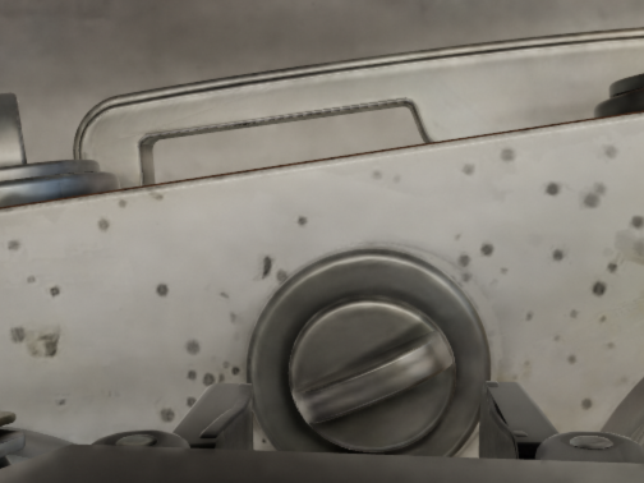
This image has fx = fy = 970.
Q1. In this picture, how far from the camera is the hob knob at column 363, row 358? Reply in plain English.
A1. Roughly 0.203m.

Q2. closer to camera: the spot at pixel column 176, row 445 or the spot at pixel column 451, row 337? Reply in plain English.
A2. It's the spot at pixel column 176, row 445.

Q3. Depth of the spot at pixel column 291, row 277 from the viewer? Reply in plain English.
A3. 0.209m, roughly.

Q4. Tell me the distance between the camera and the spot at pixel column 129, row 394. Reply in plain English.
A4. 0.218m or so.

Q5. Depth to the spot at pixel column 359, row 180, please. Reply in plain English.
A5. I'd estimate 0.212m.

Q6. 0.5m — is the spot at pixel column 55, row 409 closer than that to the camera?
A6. Yep.

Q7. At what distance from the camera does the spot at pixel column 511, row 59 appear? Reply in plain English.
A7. Somewhere near 0.336m.

